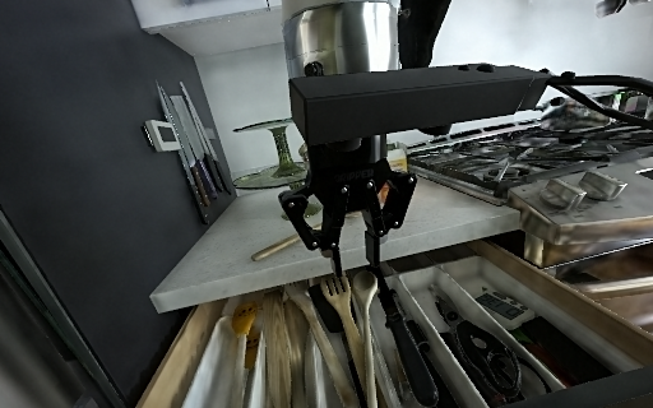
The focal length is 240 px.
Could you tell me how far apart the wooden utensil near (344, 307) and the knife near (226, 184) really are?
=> 633 millimetres
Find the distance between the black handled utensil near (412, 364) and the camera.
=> 311 millimetres
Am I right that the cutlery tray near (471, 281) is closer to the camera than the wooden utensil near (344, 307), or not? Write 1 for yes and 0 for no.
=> 0
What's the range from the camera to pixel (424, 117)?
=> 126 millimetres
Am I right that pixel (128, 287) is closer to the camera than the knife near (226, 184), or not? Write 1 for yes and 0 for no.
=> 1
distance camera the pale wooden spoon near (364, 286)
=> 483 millimetres
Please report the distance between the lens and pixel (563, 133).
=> 792 millimetres
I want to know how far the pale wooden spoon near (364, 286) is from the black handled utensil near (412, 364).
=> 181 millimetres
